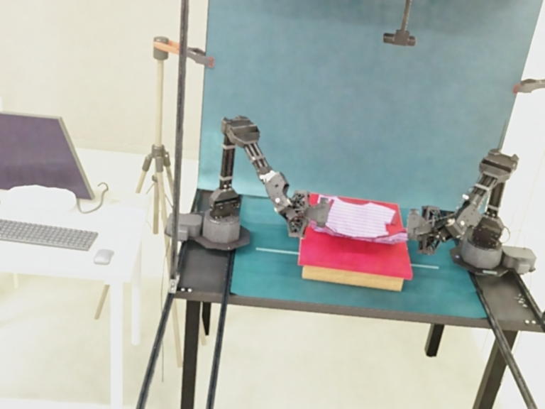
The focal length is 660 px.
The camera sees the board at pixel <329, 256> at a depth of 2.17 metres.
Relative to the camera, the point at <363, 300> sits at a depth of 2.12 metres.
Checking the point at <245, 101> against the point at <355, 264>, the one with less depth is the point at <355, 264>.
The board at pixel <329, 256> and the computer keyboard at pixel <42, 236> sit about 0.98 metres from each other.
